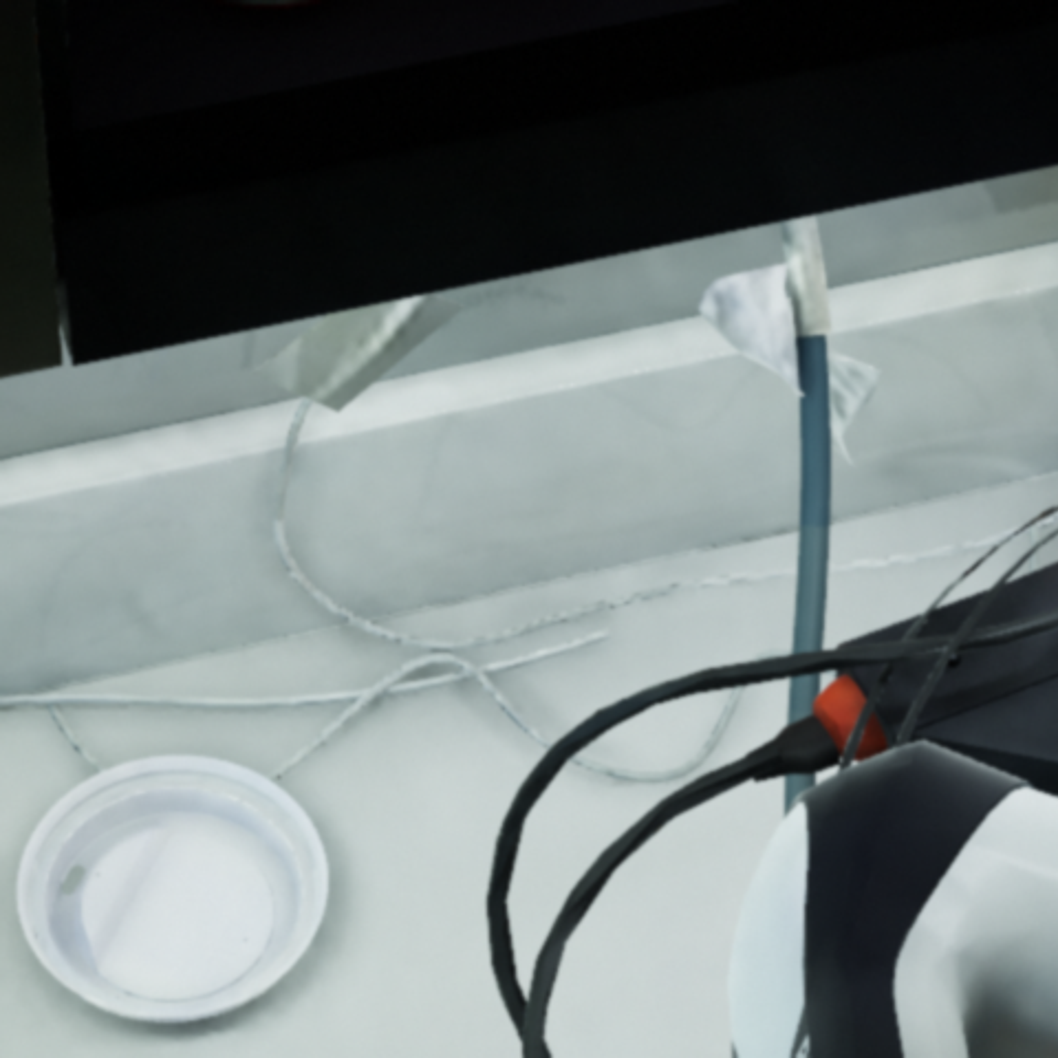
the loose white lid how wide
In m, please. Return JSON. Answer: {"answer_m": 0.09}
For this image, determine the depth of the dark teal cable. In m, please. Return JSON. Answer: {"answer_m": 1.79}
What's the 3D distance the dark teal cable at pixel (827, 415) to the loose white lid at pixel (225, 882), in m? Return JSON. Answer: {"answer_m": 0.30}
